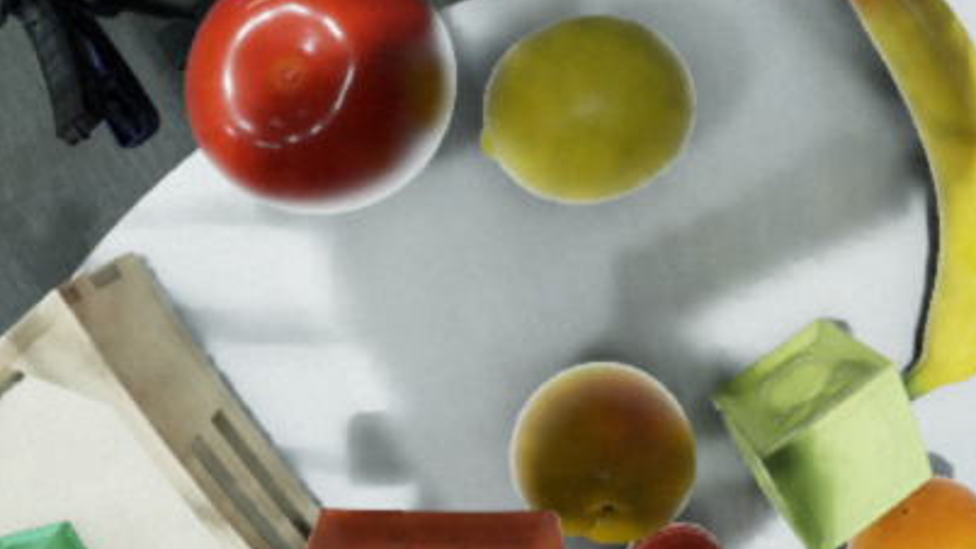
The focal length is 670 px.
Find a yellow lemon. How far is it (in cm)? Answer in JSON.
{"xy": [603, 129], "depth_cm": 16.2}
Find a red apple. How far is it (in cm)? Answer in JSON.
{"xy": [311, 95], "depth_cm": 14.6}
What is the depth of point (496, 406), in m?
0.243
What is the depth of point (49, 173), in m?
0.949
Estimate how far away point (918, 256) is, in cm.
22.4
